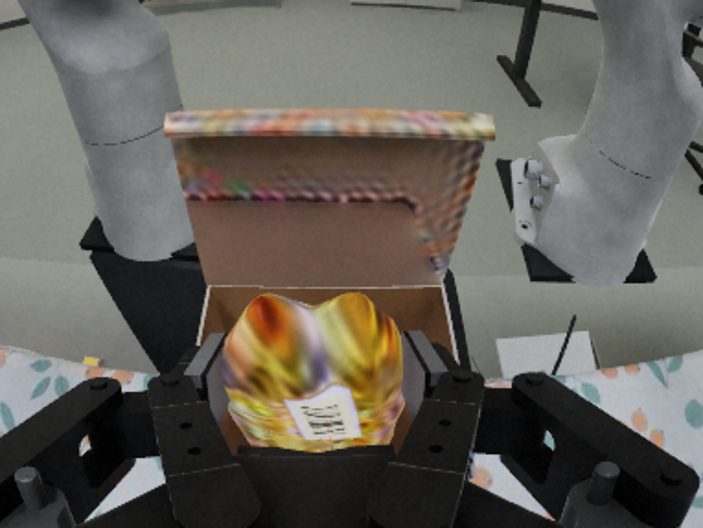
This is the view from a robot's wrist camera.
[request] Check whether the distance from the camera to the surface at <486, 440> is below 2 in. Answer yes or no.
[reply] no
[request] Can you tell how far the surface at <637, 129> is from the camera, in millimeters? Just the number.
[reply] 314
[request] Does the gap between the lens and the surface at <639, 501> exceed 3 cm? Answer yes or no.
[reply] yes
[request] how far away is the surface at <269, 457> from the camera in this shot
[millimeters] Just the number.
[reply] 79
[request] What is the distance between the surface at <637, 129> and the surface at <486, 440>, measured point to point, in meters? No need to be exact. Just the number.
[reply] 0.34
